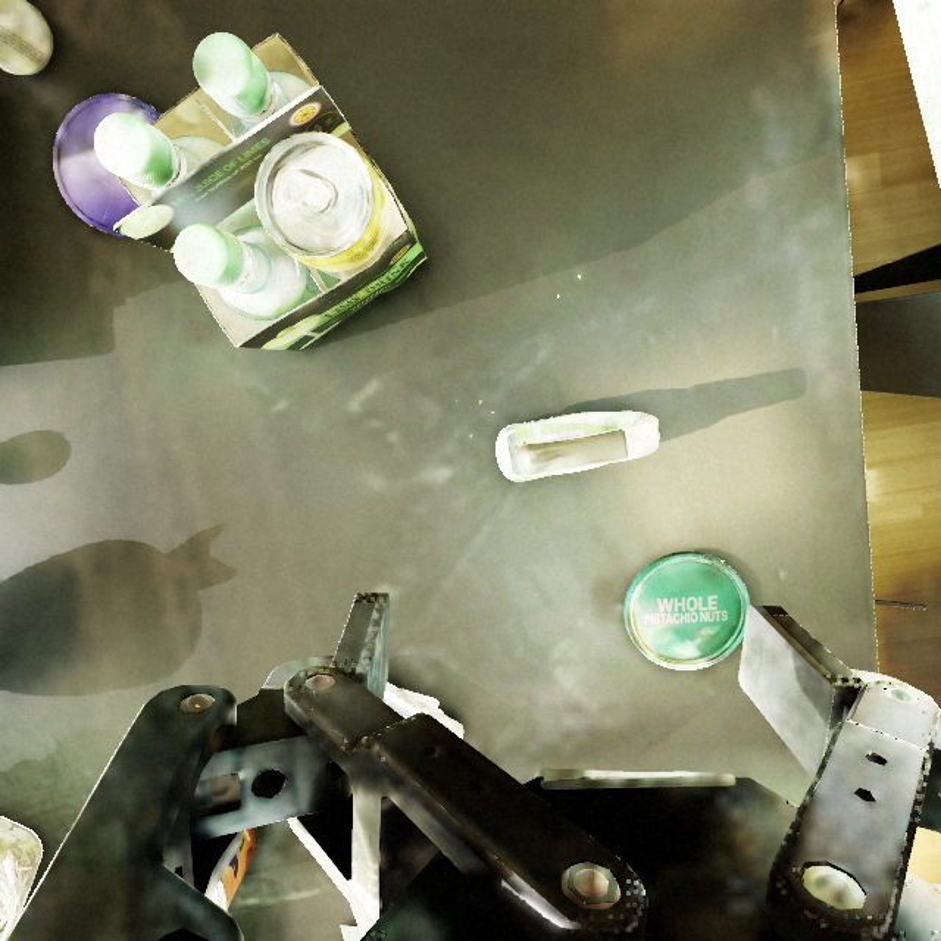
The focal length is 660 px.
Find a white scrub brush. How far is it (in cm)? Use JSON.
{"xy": [577, 452], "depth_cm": 39.2}
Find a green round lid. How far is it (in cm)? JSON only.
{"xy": [677, 612], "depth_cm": 47.1}
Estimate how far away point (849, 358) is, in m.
0.441
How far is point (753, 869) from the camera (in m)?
0.079
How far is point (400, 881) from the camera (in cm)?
9.4
